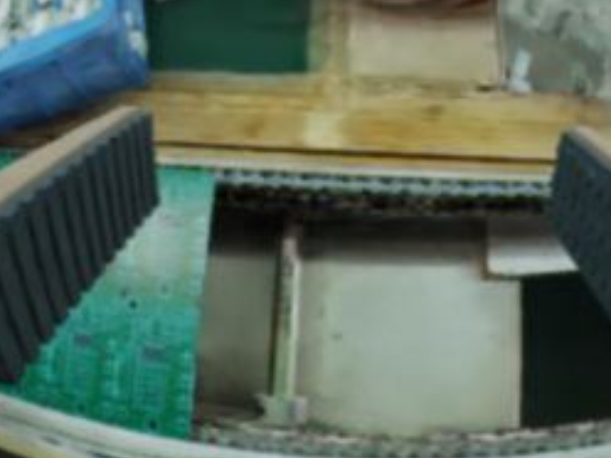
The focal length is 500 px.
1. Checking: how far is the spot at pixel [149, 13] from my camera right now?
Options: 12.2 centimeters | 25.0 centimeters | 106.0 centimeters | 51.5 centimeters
25.0 centimeters
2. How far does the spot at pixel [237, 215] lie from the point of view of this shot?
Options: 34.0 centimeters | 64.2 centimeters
34.0 centimeters
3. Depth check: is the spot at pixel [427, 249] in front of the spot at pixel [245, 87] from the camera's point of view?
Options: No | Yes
No
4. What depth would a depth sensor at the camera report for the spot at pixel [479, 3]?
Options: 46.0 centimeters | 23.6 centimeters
23.6 centimeters
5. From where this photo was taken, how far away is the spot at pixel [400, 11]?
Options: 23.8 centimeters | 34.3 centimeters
23.8 centimeters
